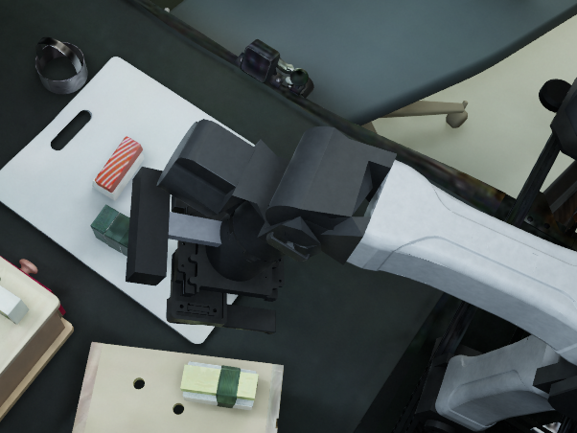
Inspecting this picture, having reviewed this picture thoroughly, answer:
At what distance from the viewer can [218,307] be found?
60.8 cm

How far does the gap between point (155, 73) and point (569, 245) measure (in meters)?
0.64

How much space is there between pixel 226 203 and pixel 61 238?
48.5cm

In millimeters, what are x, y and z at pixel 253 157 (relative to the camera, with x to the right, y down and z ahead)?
(-25, -42, 506)

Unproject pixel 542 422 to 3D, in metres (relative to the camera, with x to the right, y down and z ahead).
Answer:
(0.314, 0.256, 0.885)

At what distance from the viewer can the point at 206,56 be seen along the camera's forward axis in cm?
106.5

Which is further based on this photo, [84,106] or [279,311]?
[84,106]

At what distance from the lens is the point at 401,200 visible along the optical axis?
461 mm

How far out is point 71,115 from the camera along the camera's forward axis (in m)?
0.99

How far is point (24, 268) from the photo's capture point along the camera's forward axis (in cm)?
83.7

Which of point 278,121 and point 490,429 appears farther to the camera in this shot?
point 278,121

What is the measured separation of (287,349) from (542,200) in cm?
42.5

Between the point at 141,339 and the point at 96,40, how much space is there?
46.8 centimetres

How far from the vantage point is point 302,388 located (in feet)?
2.87

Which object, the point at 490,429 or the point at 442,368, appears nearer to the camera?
the point at 442,368

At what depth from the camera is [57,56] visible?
3.402 feet

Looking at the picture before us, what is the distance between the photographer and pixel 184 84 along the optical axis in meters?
1.04
